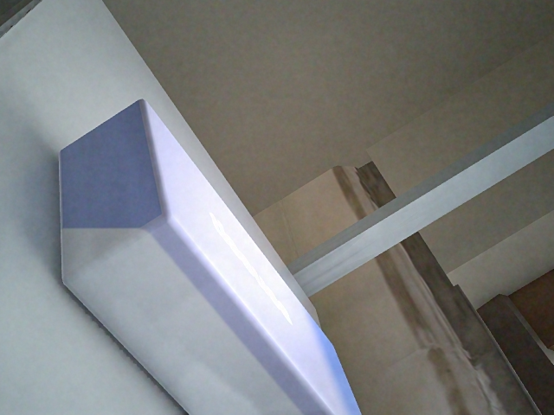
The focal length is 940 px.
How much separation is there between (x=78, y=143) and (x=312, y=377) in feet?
0.499

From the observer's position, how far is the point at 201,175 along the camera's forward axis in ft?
1.504

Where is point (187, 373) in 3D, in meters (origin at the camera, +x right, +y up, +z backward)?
(-0.037, -0.068, -0.388)

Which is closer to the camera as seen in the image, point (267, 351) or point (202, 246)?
point (202, 246)

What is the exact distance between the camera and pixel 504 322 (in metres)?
0.922

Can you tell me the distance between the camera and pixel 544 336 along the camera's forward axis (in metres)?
0.879

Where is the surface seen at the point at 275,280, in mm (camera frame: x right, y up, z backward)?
(-1, -38, -484)

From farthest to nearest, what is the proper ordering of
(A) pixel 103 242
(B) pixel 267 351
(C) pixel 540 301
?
(C) pixel 540 301 > (B) pixel 267 351 > (A) pixel 103 242

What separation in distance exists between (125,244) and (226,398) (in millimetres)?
90

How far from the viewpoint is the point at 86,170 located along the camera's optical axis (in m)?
0.411

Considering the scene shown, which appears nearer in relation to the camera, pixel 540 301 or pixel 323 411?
pixel 323 411

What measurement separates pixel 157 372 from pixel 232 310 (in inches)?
1.63

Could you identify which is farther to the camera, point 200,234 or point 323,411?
point 323,411

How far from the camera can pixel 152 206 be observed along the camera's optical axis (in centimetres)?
35.8

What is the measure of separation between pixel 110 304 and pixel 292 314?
13.1 cm

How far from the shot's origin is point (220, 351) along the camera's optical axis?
0.386 meters

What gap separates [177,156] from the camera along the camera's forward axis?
1.415 feet

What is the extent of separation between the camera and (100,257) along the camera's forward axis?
1.155 feet

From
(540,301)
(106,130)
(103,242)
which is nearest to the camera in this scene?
(103,242)

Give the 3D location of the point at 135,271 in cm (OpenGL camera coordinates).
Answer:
(-5.4, -2.5, -35.7)

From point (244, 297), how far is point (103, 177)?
0.259ft

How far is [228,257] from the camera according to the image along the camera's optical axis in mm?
403

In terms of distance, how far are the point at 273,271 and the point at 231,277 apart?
4.38 inches
